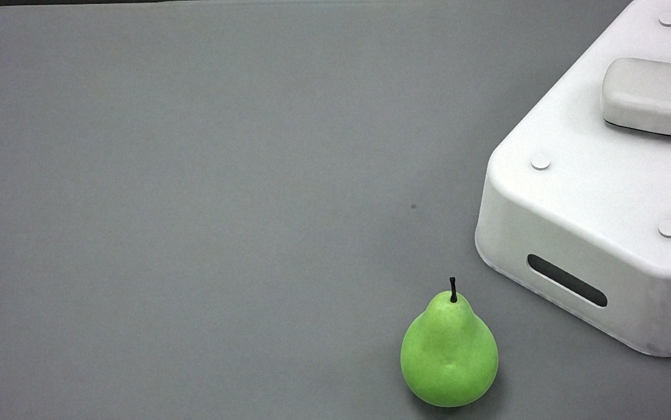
The real width of the green pear is roughly 69 mm.
The green pear has a depth from the camera of 997 mm.
